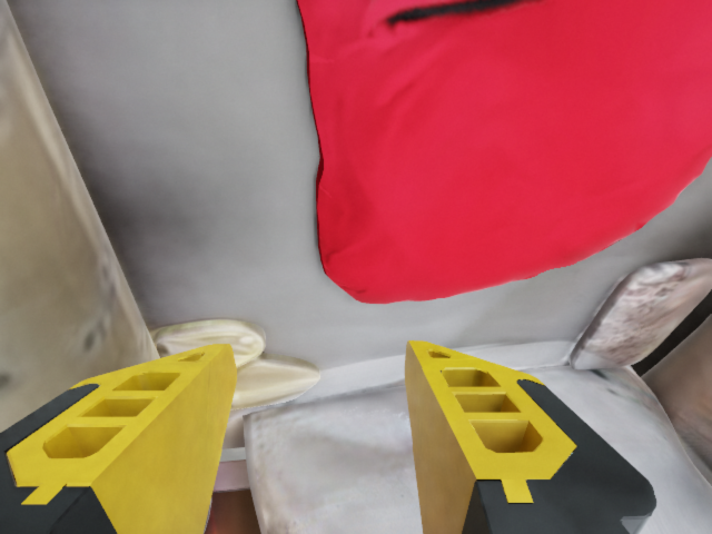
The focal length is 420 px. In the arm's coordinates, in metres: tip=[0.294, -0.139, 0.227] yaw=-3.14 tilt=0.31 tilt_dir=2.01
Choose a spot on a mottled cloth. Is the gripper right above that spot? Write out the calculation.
Mottled cloth: at (652, 298)
Spot straight below the gripper: (301, 128)
Gap right in the image ≈ 0.279 m
Gap up in the image ≈ -0.168 m
Image right, in the arm's axes = (cos(yaw), sin(yaw)) = (cos(-3.14), sin(-3.14)) = (-1.000, -0.002)
Image up, in the arm's axes = (-sin(yaw), cos(yaw)) = (0.002, -1.000)
Move = gap right * image right + gap up * image up = 0.279 * (-1.000, -0.002) + (-0.168) * (0.002, -1.000) = (-0.279, 0.167) m
Goal = tip + move = (0.294, -0.139) + (-0.279, 0.167) = (0.015, 0.028) m
Length of the move = sqrt((-0.279)^2 + 0.167^2) = 0.325 m
Lined up (within 0.02 m)? 0.325 >= 0.02, so no
